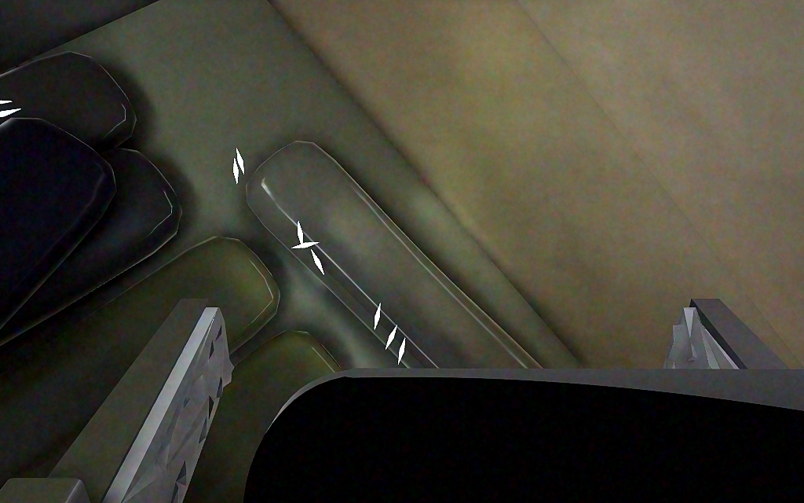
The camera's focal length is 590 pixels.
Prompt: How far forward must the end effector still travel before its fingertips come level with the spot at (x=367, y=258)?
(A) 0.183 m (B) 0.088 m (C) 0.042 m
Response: A

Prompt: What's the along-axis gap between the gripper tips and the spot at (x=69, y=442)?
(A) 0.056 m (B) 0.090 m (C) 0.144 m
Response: B

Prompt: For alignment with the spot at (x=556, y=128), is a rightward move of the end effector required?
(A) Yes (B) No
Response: A

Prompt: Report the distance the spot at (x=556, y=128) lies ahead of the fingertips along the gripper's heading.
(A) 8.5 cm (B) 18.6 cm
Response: B

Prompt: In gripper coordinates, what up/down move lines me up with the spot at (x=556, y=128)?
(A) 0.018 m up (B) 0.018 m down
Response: B

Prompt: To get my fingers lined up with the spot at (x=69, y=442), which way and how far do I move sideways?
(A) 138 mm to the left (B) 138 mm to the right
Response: A

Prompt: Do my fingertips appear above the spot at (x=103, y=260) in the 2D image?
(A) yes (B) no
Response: B

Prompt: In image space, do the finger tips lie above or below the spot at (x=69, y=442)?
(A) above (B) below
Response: A

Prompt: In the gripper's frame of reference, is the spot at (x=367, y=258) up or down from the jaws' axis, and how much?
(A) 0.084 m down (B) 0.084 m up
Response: A

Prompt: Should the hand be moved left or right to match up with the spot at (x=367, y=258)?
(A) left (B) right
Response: A

